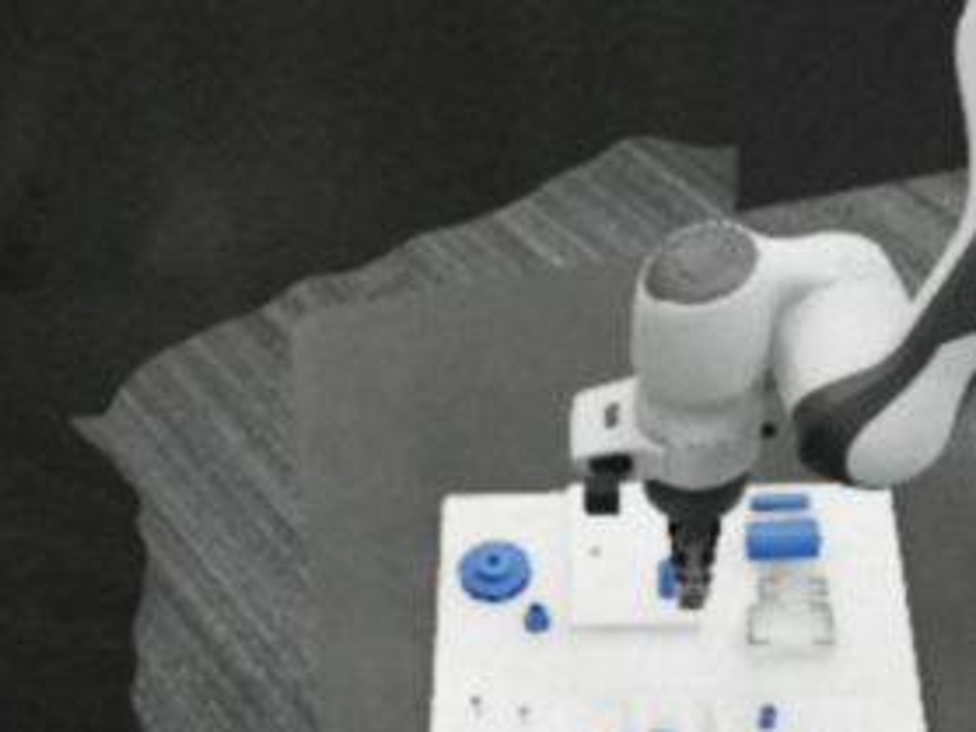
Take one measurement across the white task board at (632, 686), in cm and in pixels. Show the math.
True span ≈ 38.4 cm
Endpoints: (434, 686), (919, 686)
Span in pixels = 919 - 434 = 485 px
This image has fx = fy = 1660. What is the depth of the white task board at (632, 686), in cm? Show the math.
Depth = focal length · true span / span in pixels = 1660 · 38.4 / 485 = 131.4 cm
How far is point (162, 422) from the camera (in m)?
2.678
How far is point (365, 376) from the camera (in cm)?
162.6
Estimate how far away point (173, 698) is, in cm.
235.1
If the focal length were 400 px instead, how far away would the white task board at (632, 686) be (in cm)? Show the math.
Depth = focal length · true span / span in pixels = 400 · 38.4 / 485 = 31.7 cm
